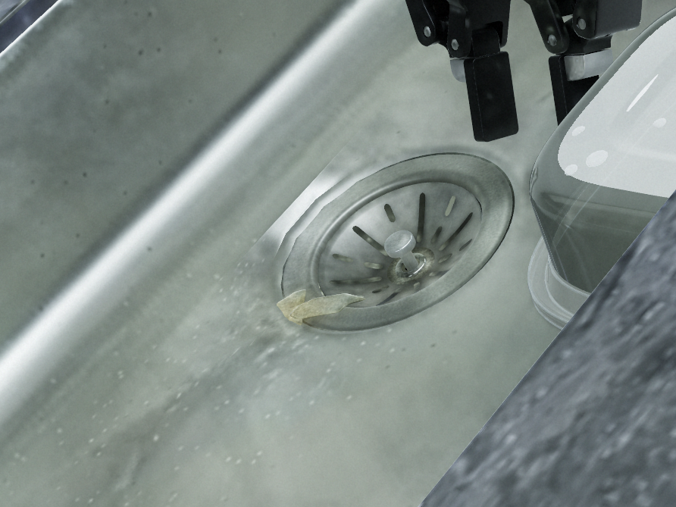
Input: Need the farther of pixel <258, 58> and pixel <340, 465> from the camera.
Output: Pixel <258, 58>
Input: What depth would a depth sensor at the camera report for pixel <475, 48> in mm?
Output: 772 mm
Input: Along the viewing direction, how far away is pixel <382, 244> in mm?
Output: 827 mm
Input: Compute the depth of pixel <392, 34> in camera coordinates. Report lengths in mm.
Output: 906 mm
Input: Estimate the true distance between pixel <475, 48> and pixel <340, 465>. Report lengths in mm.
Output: 201 mm
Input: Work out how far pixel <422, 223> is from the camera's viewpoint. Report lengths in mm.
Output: 824 mm
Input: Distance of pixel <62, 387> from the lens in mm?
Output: 805 mm
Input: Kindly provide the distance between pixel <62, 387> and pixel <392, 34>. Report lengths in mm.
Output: 255 mm
